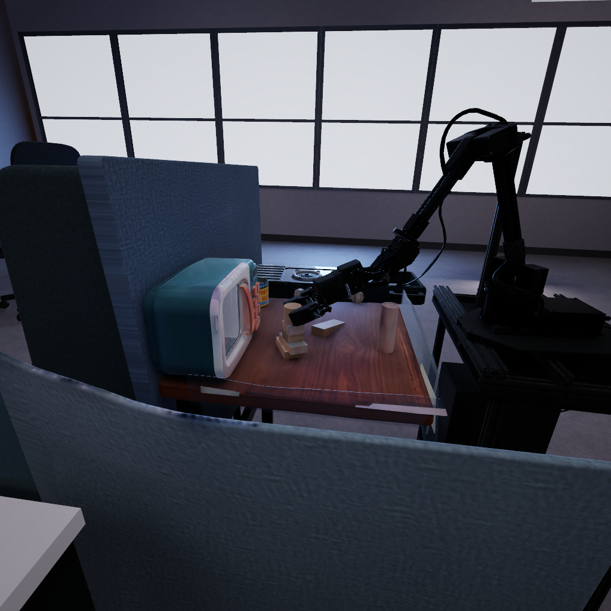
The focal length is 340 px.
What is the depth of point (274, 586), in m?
0.373
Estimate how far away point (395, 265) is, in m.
0.569
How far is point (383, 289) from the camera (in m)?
0.843
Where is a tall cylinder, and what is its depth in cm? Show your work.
Position in the image: (392, 315)
Endpoints: (384, 353), (390, 302)
Apparent size = √((390 − 384)² + (353 − 302)²) = 51 px
Physical size ≈ 9.3 cm
Depth = focal length × physical size / apparent size = 340 × 9.3 / 51 = 62.0 cm
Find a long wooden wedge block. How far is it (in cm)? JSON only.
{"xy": [322, 333], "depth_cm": 66.4}
